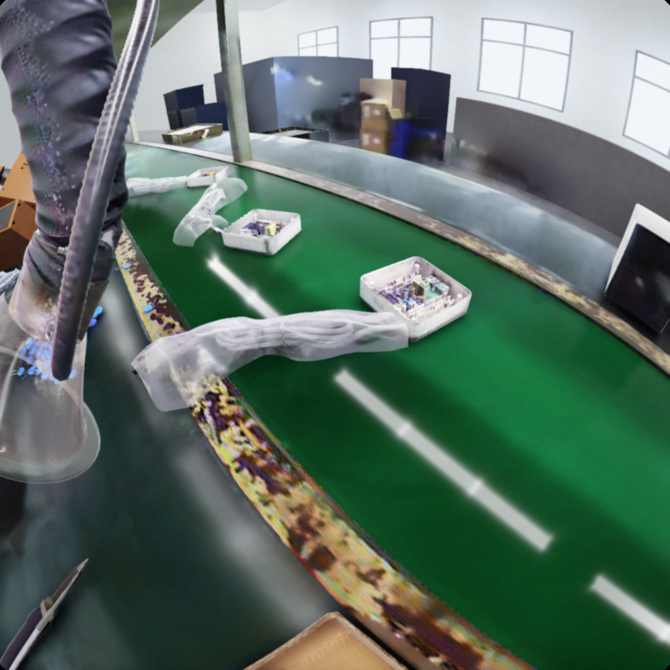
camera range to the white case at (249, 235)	462mm
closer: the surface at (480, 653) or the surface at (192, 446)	The surface at (480, 653)
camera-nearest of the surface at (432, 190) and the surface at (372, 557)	The surface at (372, 557)
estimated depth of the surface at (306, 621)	141mm
